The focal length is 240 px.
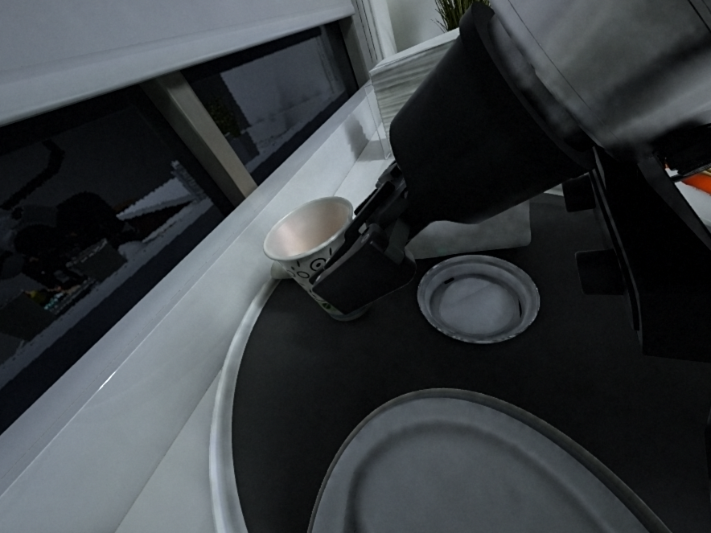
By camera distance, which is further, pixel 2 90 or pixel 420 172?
pixel 2 90

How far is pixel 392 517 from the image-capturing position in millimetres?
67

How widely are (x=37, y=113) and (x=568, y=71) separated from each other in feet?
1.367

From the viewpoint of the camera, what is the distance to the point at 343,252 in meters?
0.152

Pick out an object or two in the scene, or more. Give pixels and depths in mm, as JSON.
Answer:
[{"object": "clear box", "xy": [383, 134], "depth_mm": 546}, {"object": "white cup lid", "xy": [483, 314], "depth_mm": 223}]

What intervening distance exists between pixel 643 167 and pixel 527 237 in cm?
14.3

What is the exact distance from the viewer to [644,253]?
89 millimetres

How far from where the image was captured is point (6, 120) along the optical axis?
0.643 ft

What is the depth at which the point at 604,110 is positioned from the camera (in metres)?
0.066

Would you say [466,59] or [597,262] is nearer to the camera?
[466,59]

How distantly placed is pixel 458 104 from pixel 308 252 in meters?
0.131

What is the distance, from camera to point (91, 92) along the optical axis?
0.244 metres

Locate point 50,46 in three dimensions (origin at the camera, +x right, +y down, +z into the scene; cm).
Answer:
(-32.1, -23.2, 21.8)

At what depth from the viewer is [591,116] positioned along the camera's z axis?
0.222ft

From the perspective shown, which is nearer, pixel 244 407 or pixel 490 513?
pixel 490 513

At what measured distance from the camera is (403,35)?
3.396ft

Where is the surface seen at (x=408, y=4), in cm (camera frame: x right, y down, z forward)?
(21.1, -109.2, 95.7)

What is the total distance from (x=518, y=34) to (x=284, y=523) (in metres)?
0.276
